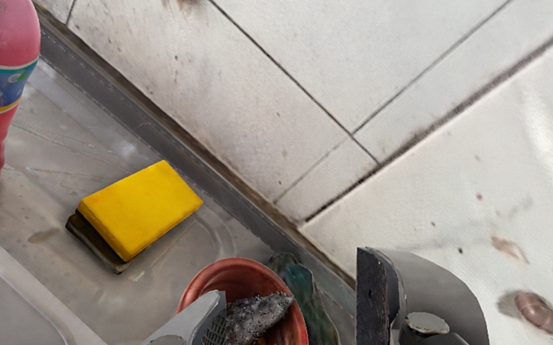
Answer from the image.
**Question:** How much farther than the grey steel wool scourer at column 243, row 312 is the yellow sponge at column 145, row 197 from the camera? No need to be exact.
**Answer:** 6 cm

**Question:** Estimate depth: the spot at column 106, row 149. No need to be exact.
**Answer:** 42 cm

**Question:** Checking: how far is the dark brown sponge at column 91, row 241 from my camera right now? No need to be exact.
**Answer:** 33 cm

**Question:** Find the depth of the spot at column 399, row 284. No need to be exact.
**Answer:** 7 cm

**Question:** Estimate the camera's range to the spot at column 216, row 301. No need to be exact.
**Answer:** 10 cm

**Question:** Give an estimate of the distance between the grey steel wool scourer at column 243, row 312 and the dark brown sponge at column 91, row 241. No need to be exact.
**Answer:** 17 cm

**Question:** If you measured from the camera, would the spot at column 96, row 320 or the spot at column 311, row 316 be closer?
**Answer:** the spot at column 96, row 320

